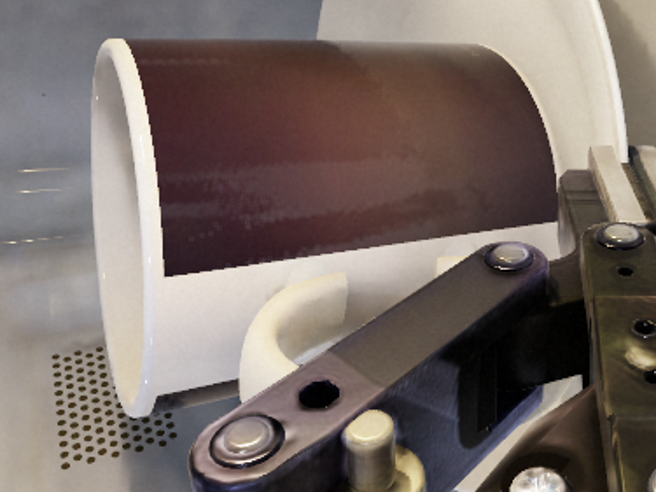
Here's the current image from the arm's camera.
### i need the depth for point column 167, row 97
16.4 cm

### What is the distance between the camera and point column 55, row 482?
30.5 cm

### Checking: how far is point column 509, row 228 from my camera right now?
18.6 cm

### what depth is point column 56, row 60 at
35.1 cm

